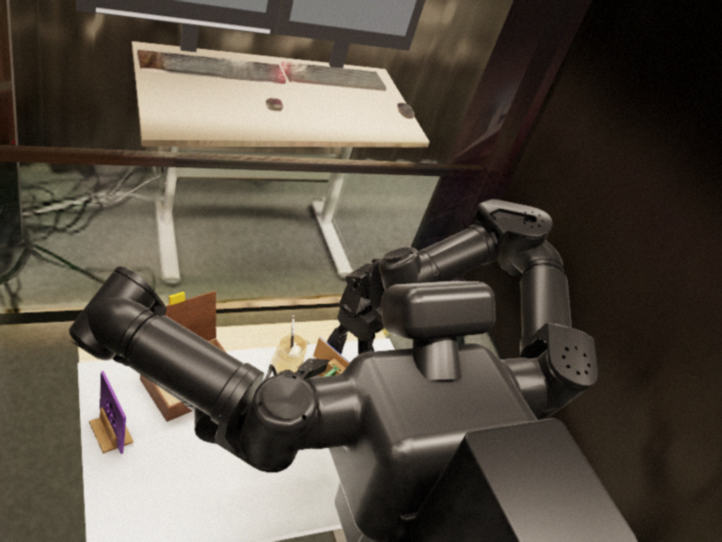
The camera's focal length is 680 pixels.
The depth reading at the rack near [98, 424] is 57.1 inches.
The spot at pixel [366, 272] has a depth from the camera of 49.7 inches.
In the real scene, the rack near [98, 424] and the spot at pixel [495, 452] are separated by 38.3 inches, point to point.
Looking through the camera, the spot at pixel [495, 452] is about 31.6 inches away.
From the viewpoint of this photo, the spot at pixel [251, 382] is 36.2 inches away.
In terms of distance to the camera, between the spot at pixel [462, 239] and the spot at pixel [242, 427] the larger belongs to the spot at pixel [462, 239].
